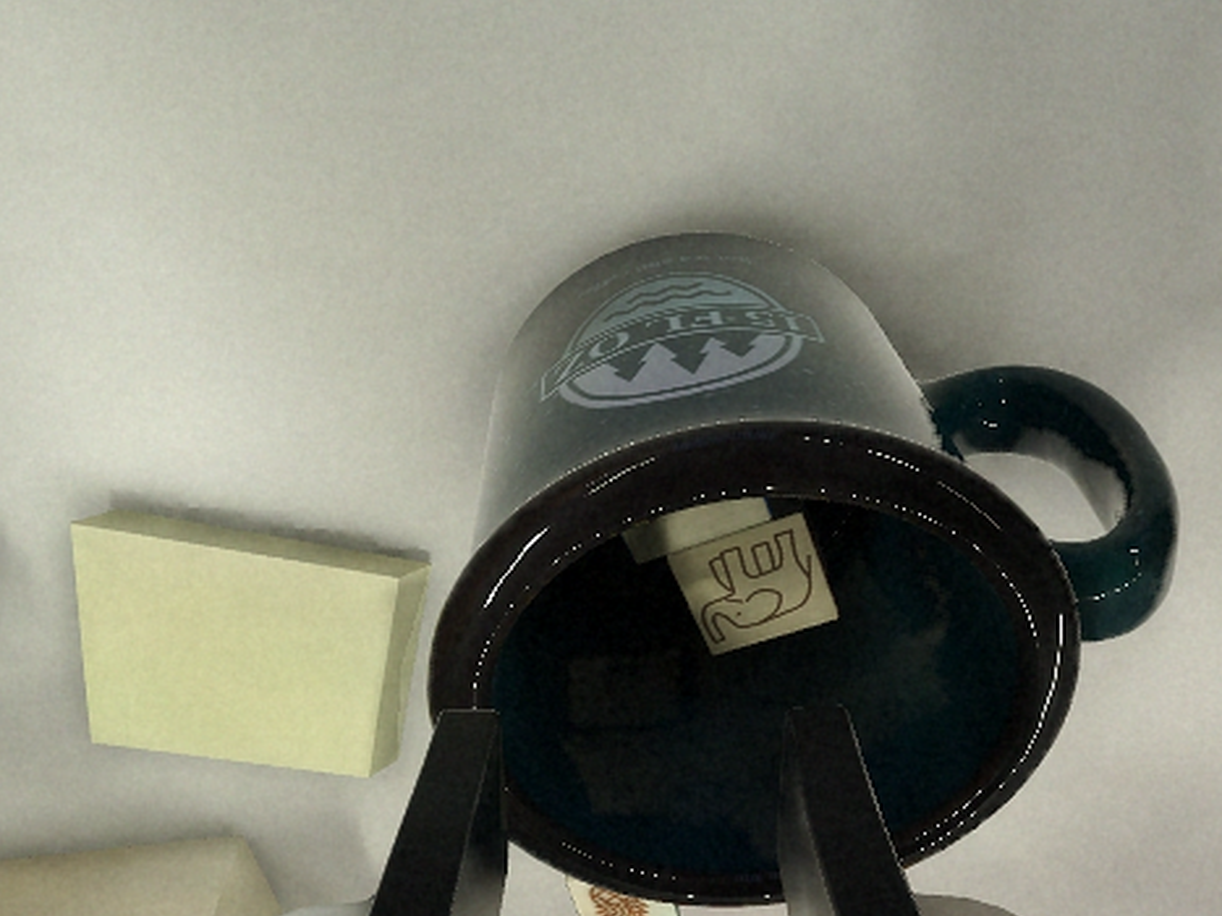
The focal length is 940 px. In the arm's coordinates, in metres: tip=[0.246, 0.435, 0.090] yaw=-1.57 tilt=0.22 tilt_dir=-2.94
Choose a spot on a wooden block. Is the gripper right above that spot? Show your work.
Wooden block: at (718, 577)
Where the gripper would land: (623, 450)
Offset right in the image ≈ 0.020 m
Offset up in the image ≈ -0.032 m
Image right, in the arm's axes = (cos(yaw), sin(yaw)) = (cos(-1.57), sin(-1.57)) = (0.001, -1.000)
Image up, in the arm's axes = (-sin(yaw), cos(yaw)) = (1.000, 0.001)
Move = offset right × image right + offset up × image up = 0.020 × (0.001, -1.000) + (-0.032) × (1.000, 0.001) = (-0.032, -0.020) m
New position = tip + move = (0.246, 0.435) + (-0.032, -0.020) = (0.214, 0.415) m
Length of the move = √((-0.032)² + (-0.020)²) = 0.038 m
Lined up (within 0.02 m)? 0.038 ≥ 0.02, so no
